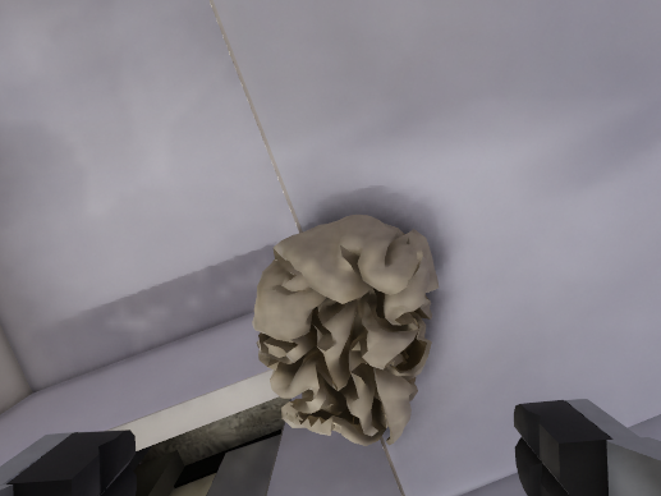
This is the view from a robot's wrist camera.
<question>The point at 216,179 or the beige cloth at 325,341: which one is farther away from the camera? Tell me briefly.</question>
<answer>That's the point at 216,179.</answer>
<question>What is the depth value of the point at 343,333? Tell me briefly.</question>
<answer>13.2 centimeters from the camera.</answer>
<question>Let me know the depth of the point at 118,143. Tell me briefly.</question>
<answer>I'd say 32.3 centimeters.</answer>
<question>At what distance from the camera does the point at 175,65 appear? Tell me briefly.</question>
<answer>About 30.9 centimeters.</answer>
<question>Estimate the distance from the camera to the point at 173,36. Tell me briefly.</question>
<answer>It's 30.5 centimeters away.</answer>
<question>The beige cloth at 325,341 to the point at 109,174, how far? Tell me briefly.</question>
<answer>Around 27.8 centimeters.</answer>
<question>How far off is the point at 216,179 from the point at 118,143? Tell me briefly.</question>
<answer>I'd say 8.3 centimeters.</answer>
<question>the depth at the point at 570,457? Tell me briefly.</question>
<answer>I'd say 6.3 centimeters.</answer>
